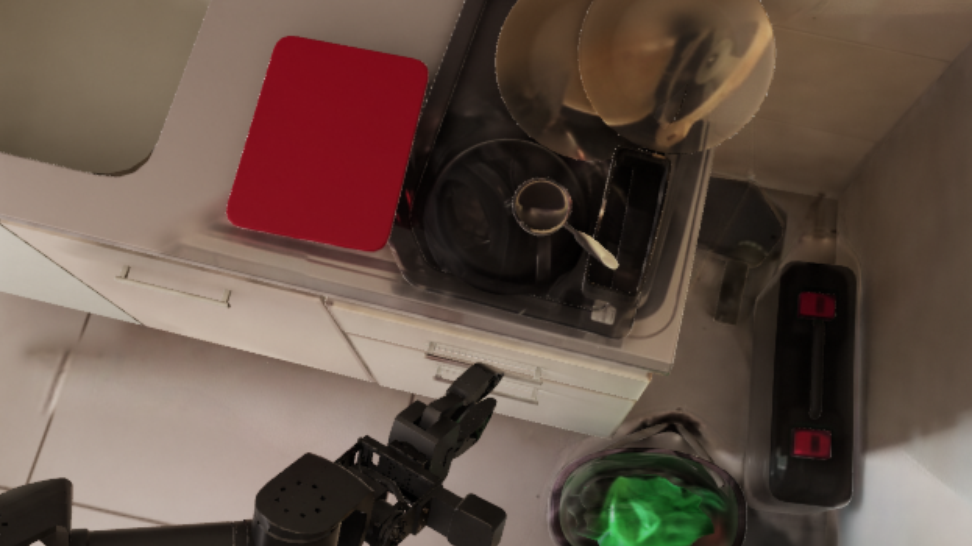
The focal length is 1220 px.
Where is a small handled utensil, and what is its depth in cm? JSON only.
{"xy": [551, 198], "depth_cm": 131.3}
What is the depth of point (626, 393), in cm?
152.8
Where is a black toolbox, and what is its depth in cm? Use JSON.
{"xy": [801, 333], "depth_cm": 194.8}
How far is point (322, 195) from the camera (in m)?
1.299
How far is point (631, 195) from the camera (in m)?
1.377
